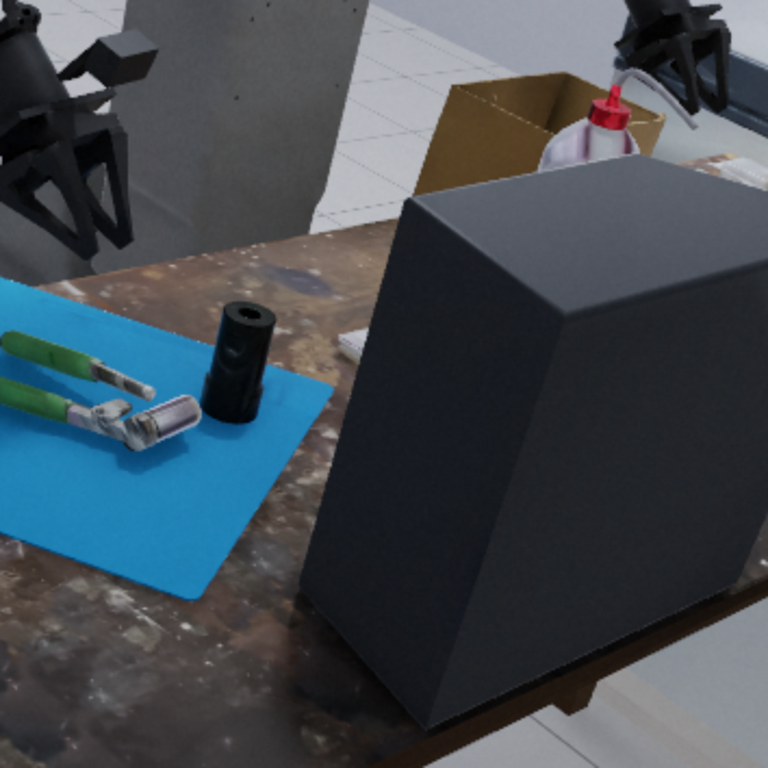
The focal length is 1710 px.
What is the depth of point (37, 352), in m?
1.24
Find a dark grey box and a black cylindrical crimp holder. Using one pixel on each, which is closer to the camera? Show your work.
Dark grey box: pixel (519, 367), depth ~ 87.6 cm
Black cylindrical crimp holder: pixel (239, 328), depth ~ 120.3 cm
Comparison: 87.6 < 120.3
Answer: dark grey box
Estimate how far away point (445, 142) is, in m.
1.63
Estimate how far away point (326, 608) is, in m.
1.05
